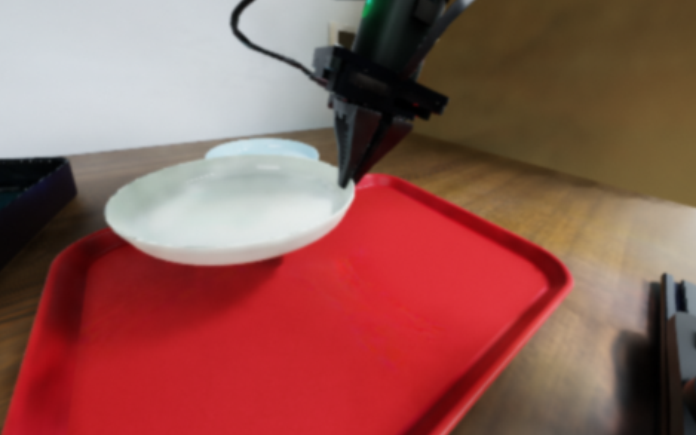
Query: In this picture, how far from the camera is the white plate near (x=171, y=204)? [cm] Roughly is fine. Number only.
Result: 23
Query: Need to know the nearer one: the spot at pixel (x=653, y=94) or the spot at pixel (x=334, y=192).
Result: spot at pixel (x=334, y=192)
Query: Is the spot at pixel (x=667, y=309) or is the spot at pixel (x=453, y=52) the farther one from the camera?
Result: spot at pixel (x=453, y=52)
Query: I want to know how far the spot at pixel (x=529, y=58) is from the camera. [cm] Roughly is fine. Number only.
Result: 58
